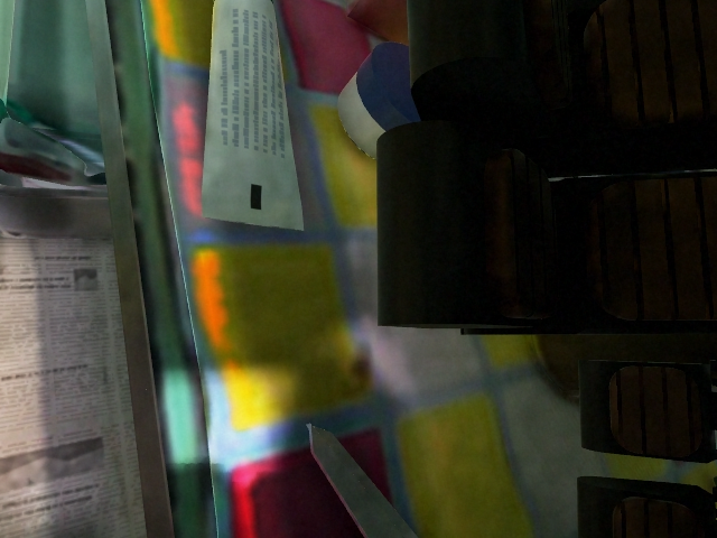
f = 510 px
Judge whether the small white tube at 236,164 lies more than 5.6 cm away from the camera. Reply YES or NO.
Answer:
YES
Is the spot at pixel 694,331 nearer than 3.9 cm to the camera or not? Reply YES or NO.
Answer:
NO
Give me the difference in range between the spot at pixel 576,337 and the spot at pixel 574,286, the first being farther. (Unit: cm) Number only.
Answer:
9.1
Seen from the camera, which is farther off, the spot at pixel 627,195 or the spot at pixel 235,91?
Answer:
spot at pixel 235,91
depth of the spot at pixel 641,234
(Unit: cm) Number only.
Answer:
6.2
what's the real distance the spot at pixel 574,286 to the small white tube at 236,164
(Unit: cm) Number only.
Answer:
8.7
